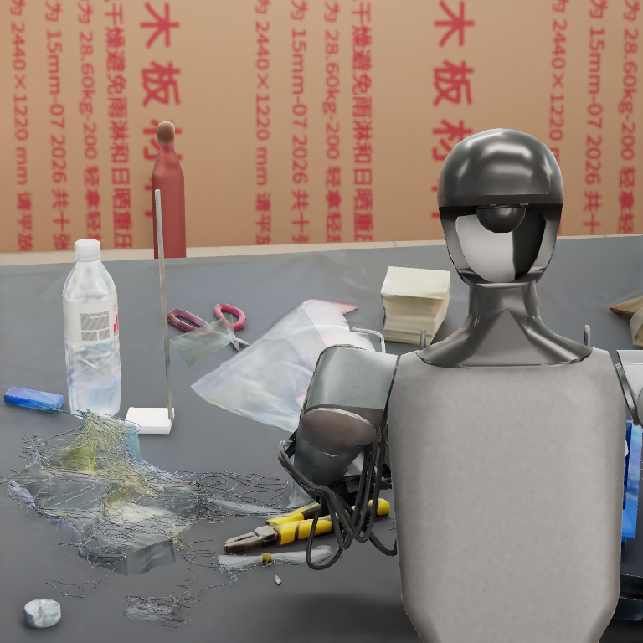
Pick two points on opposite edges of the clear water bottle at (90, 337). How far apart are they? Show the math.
Real span ≈ 6.6 cm
Endpoints: (64, 339), (118, 336)
Span in pixels = sqrt((118 - 64)^2 + (339 - 336)^2) = 54 px
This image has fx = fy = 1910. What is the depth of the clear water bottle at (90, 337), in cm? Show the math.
Distance from the camera = focal length * real span / span in pixels = 1910 * 6.6 / 54 = 233.4 cm
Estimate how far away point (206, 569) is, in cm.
200.1
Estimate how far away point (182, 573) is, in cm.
199.3
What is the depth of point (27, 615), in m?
1.89
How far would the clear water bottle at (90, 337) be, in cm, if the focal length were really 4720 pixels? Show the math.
Distance from the camera = focal length * real span / span in pixels = 4720 * 6.6 / 54 = 576.9 cm
